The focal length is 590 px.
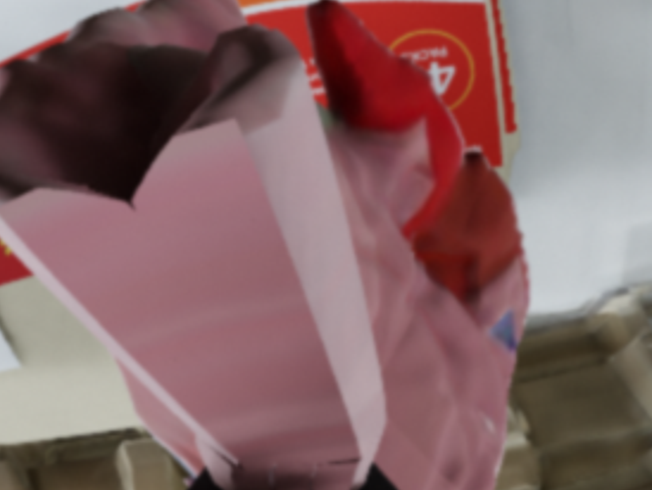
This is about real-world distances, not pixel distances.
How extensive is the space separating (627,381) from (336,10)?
0.942 ft

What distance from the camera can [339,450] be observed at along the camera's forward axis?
0.067 meters

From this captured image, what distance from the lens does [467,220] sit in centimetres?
15.2

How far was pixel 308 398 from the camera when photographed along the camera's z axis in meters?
0.057

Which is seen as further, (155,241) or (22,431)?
(22,431)

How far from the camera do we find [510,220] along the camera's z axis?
166 mm

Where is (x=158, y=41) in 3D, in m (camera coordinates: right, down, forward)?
(-0.021, -0.028, 0.073)

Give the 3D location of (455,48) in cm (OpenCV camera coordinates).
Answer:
(4.3, -6.6, 18.8)

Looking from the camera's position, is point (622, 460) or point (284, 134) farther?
point (622, 460)

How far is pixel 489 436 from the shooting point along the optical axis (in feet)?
0.495

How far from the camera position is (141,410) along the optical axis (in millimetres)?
117

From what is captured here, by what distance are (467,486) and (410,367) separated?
3.8 centimetres

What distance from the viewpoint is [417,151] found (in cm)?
13.6

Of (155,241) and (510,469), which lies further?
(510,469)

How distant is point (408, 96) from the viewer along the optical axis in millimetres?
136

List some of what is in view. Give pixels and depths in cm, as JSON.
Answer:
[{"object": "pink cloth", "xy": [186, 196], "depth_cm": 3.7}]

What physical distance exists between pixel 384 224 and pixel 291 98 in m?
0.092

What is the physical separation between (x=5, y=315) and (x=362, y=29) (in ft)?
0.711
